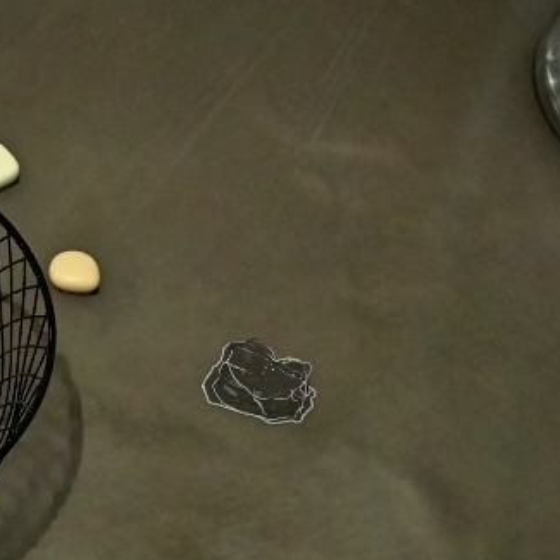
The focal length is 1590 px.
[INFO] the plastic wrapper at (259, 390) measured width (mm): 28
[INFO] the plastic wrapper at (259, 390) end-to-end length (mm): 47
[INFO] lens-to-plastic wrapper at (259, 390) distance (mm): 696
